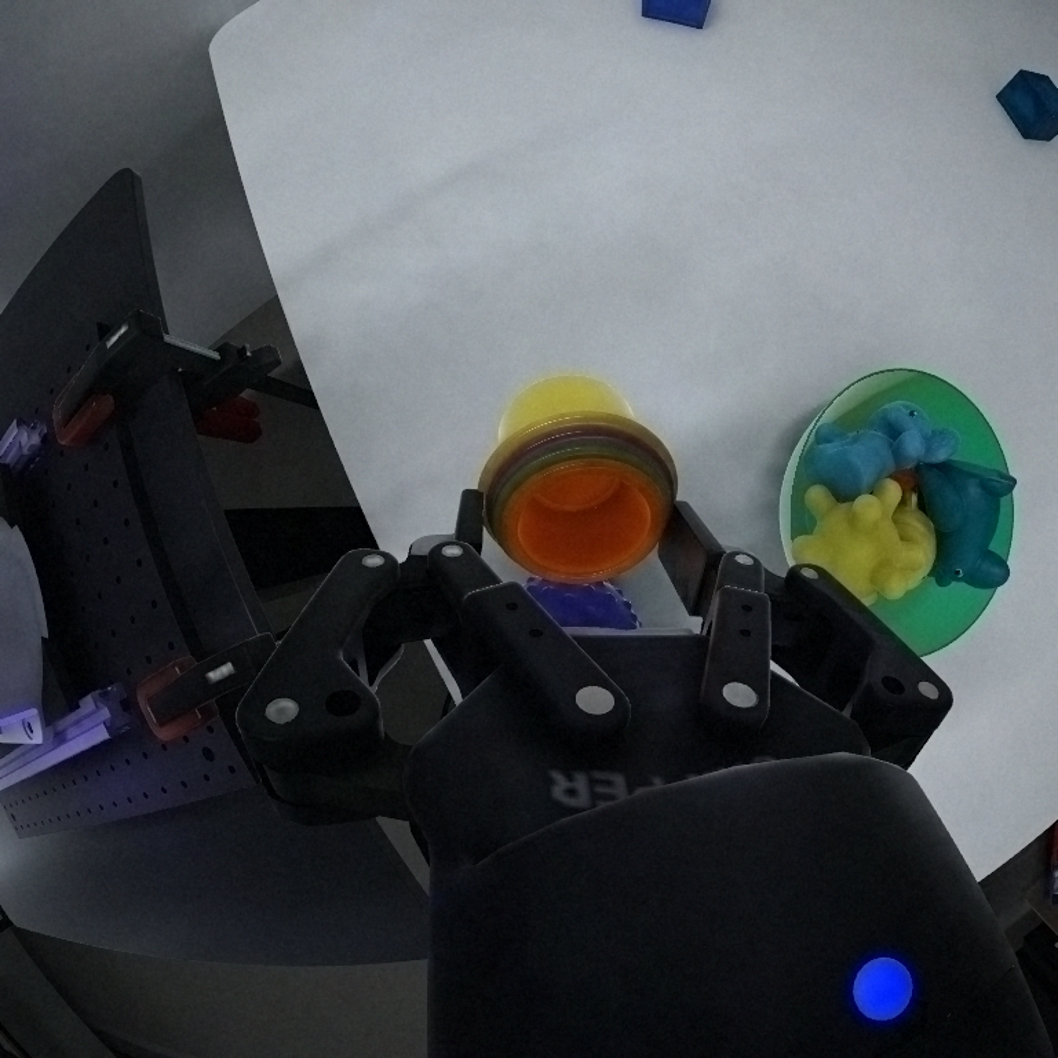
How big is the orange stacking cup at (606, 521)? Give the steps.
Actual size ≈ 5.0 cm
Opposite edges: (501, 521), (665, 521)
Size in pixels = 665 − 501 = 164 px
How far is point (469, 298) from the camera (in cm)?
32.7
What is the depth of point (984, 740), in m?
0.287
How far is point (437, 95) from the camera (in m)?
0.322
